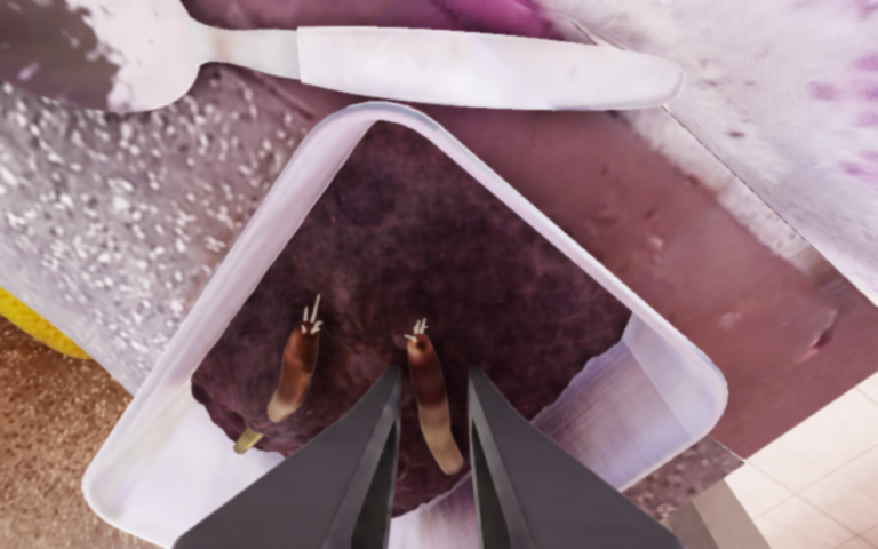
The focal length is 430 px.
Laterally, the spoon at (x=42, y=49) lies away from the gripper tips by one hundred one millimetres left.
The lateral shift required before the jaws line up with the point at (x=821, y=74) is eighty-seven millimetres right.
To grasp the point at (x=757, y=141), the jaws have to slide right.
